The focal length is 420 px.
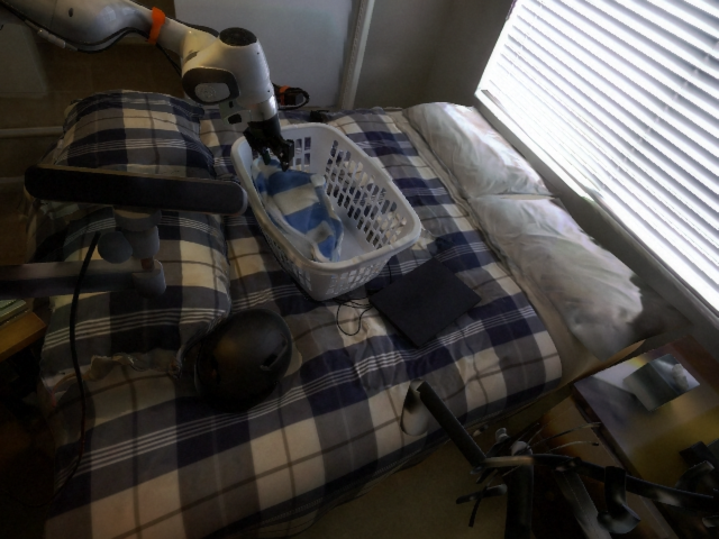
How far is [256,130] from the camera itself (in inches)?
38.61

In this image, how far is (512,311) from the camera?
139.2 cm

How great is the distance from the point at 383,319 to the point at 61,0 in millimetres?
1036

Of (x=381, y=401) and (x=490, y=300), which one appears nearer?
(x=381, y=401)

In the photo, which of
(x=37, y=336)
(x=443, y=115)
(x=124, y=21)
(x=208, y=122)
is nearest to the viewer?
(x=124, y=21)

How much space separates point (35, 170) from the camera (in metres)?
0.337

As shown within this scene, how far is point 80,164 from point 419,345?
1.069 metres

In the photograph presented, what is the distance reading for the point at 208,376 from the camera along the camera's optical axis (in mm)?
987

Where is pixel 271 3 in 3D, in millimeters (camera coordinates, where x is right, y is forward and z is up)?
(-422, 2001, 1273)

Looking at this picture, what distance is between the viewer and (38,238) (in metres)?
1.239

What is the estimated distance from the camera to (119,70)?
2374 mm

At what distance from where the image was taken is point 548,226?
1.631m

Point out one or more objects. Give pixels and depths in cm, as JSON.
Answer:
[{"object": "bike", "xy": [583, 508], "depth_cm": 73.6}, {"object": "laptop", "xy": [428, 291], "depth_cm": 139.9}, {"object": "white laundry basket", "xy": [357, 254], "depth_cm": 144.5}, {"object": "black helmet", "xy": [235, 362], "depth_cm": 97.4}, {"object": "white pillow", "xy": [466, 129], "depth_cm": 195.1}, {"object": "tissue box", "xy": [656, 384], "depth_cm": 122.4}]

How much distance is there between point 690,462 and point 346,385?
3.234 feet

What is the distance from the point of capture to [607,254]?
1629mm

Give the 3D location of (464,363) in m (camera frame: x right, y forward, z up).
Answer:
(0.311, 1.237, -0.278)

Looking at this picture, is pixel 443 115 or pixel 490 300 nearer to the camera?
pixel 490 300

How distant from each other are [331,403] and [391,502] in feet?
2.426
